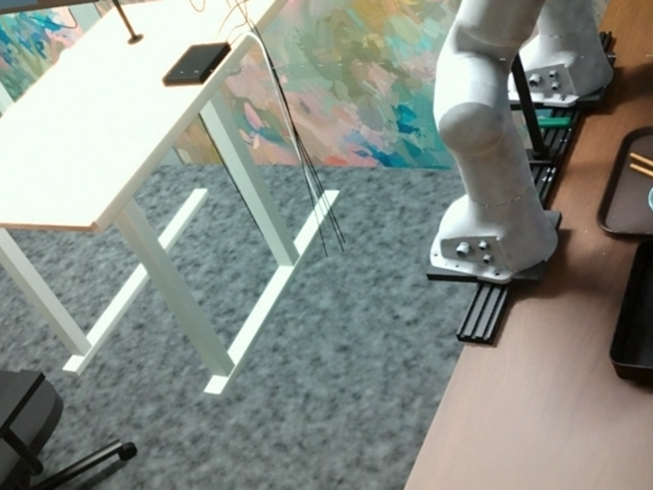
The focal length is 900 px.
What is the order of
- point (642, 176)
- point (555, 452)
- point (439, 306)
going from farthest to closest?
point (439, 306) → point (642, 176) → point (555, 452)

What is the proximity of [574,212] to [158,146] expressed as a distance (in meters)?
1.141

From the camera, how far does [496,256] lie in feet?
5.004

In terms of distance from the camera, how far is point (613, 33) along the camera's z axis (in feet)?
6.670

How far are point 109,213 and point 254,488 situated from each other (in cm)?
82.2

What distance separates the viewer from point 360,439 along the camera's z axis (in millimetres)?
2403

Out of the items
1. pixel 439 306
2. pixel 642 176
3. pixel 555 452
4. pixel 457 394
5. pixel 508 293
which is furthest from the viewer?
pixel 439 306

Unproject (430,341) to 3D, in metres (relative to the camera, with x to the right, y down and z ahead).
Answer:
(0.297, 0.274, 2.577)

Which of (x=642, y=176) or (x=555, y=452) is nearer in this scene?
(x=555, y=452)

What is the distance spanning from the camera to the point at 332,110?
10.496 ft

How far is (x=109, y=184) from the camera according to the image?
2.256 meters

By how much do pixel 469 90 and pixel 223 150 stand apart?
1.512m

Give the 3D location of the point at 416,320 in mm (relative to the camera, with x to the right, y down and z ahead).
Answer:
(266, 222, 2656)

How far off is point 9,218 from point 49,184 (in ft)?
0.447

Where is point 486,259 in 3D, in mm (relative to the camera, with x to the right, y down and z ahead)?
(271, 25, 1528)

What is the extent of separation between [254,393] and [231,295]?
0.473m

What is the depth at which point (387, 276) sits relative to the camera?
284.0 cm

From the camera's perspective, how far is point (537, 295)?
152.4 centimetres

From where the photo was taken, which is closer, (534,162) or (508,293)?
(508,293)

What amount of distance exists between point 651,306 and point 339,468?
1.156m

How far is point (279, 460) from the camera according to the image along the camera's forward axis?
2443 mm

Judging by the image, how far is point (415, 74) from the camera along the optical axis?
290.7cm

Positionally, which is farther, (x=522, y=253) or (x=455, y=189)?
(x=455, y=189)
